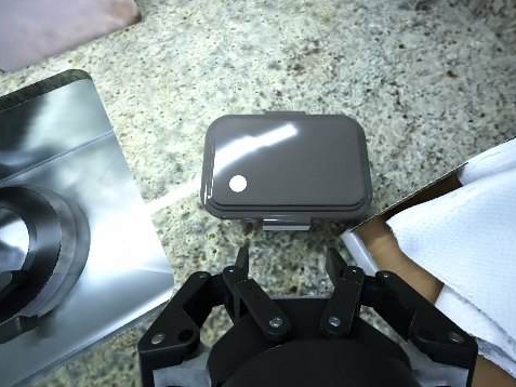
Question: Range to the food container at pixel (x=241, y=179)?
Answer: 8.3 inches

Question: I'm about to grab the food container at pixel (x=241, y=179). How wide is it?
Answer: 7.1 inches

